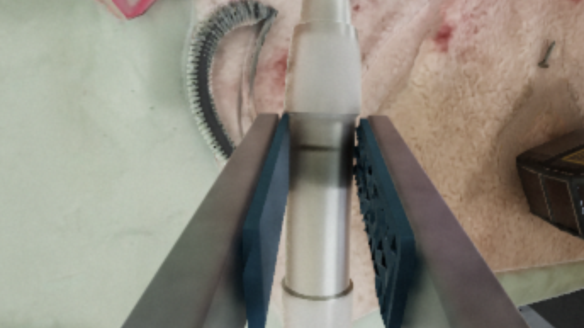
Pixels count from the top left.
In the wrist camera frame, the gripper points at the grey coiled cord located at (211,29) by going up.
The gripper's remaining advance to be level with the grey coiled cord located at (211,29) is one hundred forty-nine millimetres.
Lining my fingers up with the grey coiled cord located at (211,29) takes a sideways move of seventy-four millimetres to the left.
